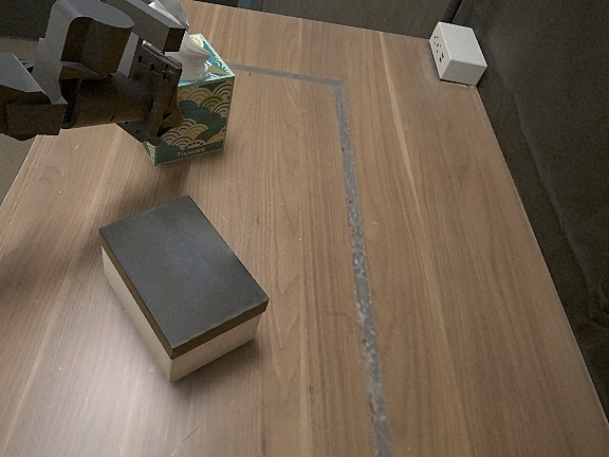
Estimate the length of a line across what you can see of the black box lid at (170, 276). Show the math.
True size ≈ 11.6 cm
Edge pixels: (134, 298), (226, 243)
Size in pixels = √((226 − 134)² + (298 − 243)²) = 107 px
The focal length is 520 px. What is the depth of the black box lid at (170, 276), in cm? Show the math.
Distance = focal length × true size ÷ size in pixels = 520 × 11.6 ÷ 107 = 56.4 cm
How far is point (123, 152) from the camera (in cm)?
76.4
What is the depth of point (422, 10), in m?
2.227
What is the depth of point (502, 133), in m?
0.887
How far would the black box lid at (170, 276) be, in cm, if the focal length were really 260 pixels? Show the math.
Distance = focal length × true size ÷ size in pixels = 260 × 11.6 ÷ 107 = 28.2 cm
